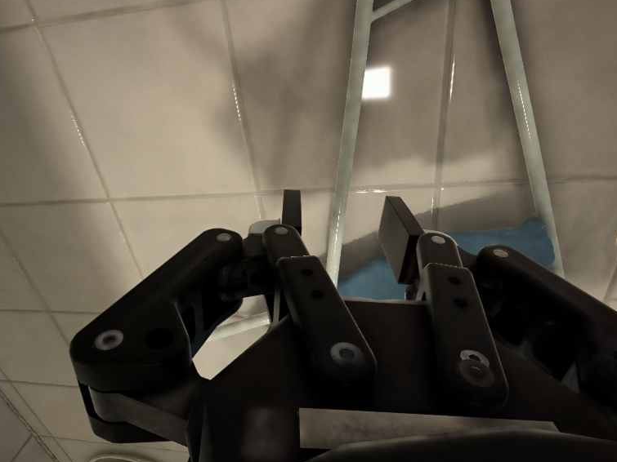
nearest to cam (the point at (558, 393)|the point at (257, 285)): point at (558, 393)
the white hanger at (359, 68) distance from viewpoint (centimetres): 17
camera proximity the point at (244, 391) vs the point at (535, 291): point at (244, 391)
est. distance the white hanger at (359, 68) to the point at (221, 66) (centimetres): 8
